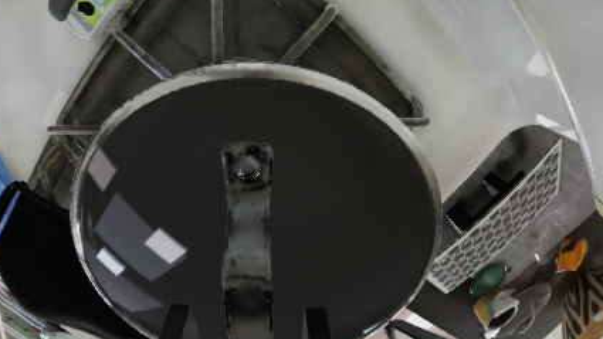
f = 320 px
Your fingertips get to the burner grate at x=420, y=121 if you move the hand 0.108 metres right, 0.044 metres up and 0.115 metres forward.
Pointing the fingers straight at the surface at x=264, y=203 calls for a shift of 0.006 metres right and 0.042 metres up.
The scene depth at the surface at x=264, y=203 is 0.105 metres.
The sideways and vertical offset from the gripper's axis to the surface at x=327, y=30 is 0.047 metres right and 0.101 metres up.
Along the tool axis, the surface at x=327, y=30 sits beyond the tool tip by 0.153 metres.
